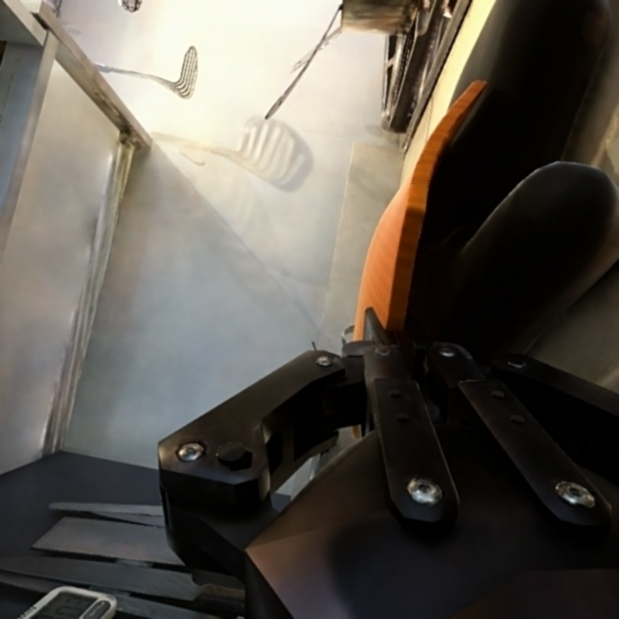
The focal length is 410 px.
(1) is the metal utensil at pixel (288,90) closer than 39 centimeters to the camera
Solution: no
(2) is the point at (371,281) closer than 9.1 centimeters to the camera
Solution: no
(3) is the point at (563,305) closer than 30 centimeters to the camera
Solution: yes
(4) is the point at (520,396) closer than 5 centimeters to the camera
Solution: no
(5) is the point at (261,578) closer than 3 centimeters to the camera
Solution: no
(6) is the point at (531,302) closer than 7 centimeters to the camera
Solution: no
